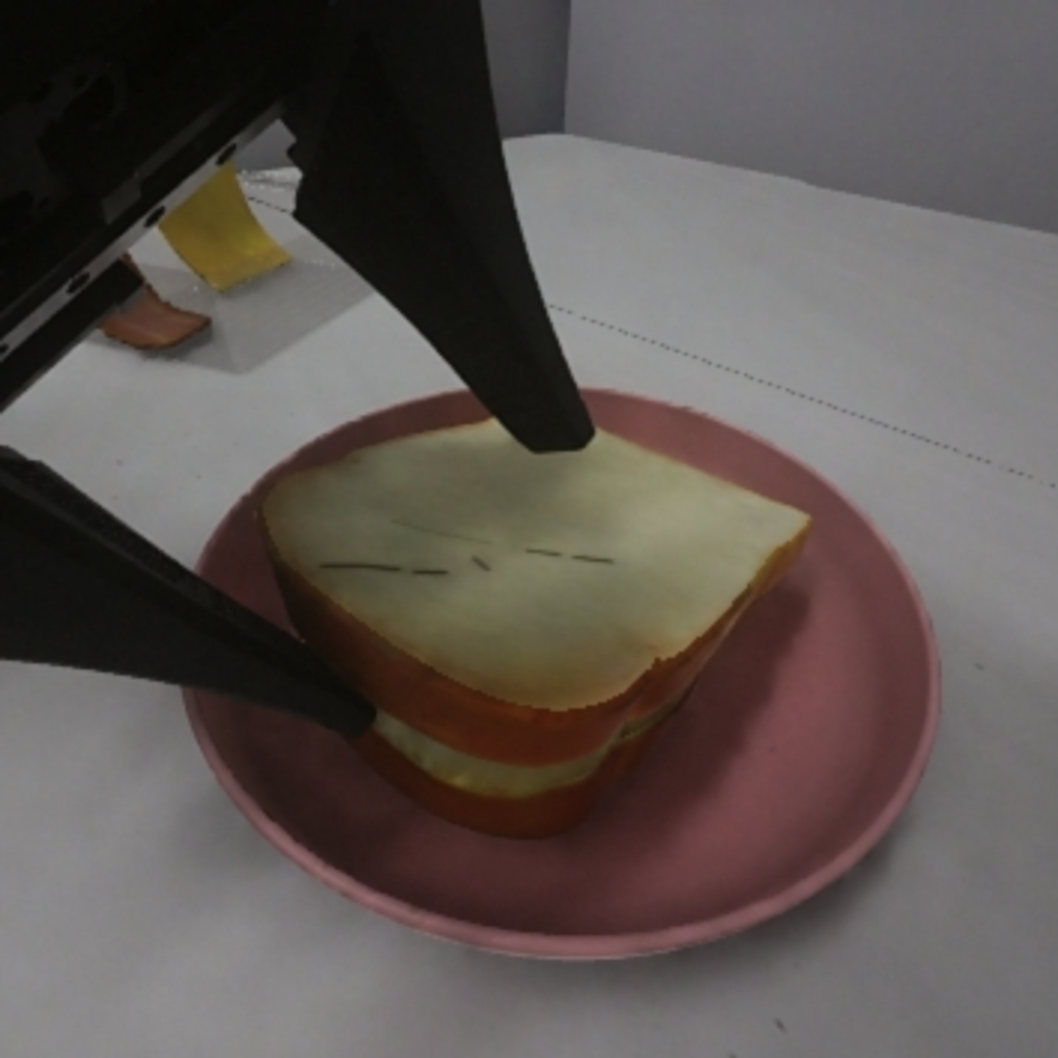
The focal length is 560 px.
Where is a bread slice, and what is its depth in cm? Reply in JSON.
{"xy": [413, 602], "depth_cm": 10.3}
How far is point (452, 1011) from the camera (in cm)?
11.8
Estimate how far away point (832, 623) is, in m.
0.186
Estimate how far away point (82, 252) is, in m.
0.078
